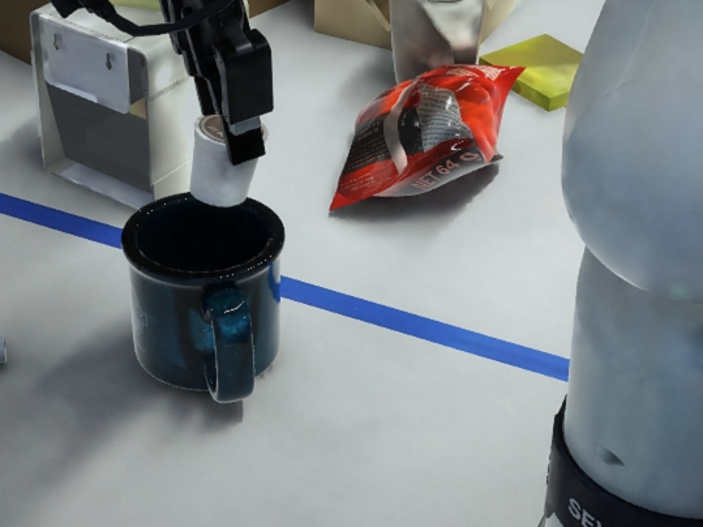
Input: Compare point (312, 211) with point (592, 68): which one is closer to the camera?
Output: Point (592, 68).
Input: what's the real distance point (412, 428) to the dark blue mug at pixel (211, 266)
Write numbers in words.
Output: One hundred eighty-three millimetres.
Input: Point (275, 243) nearer to the lens than point (557, 148)? True or false?
Output: True.
